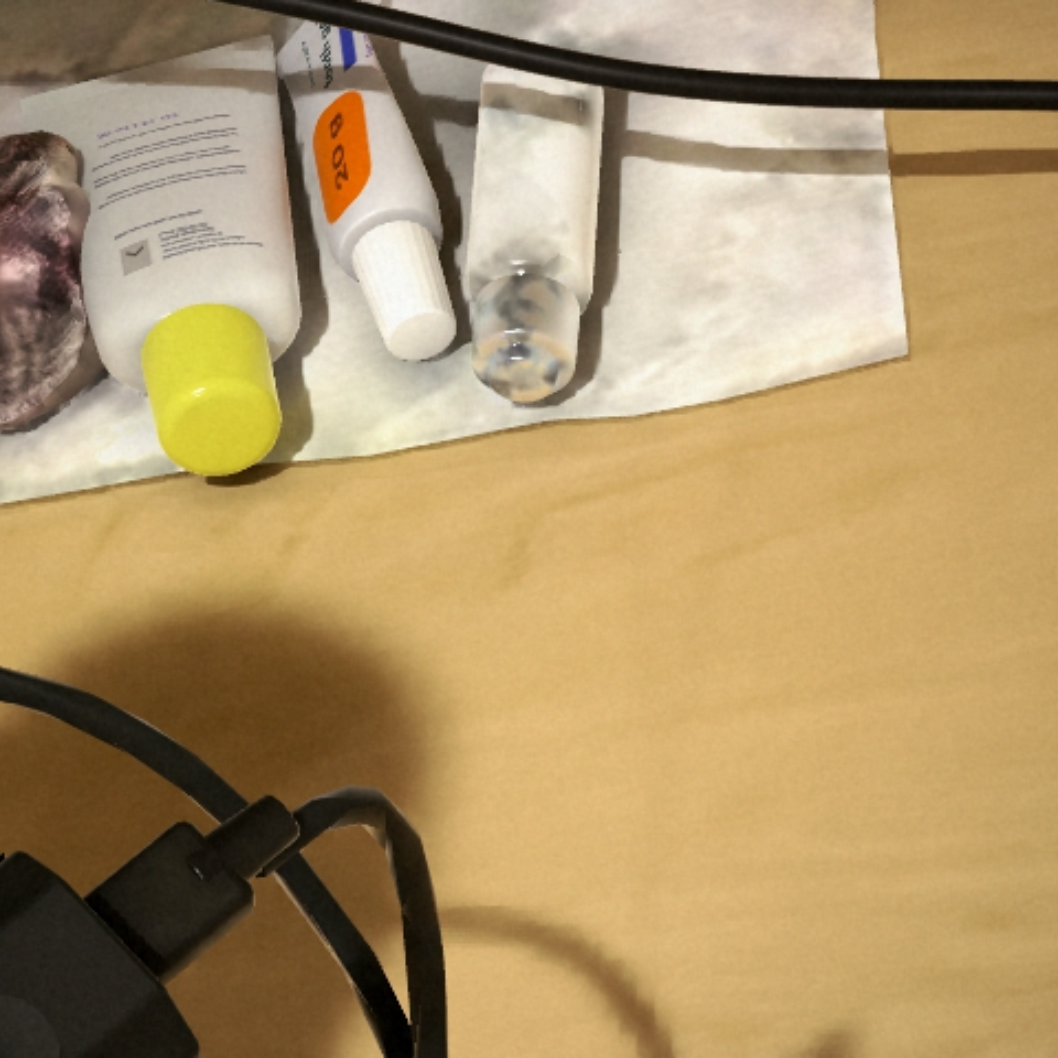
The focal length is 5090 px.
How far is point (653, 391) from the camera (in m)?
0.971
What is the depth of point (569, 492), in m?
0.962
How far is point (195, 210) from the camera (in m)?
0.997
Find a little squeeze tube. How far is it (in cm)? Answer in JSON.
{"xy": [378, 206], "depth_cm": 99.1}
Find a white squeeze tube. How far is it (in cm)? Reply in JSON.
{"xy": [184, 135], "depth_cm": 102.2}
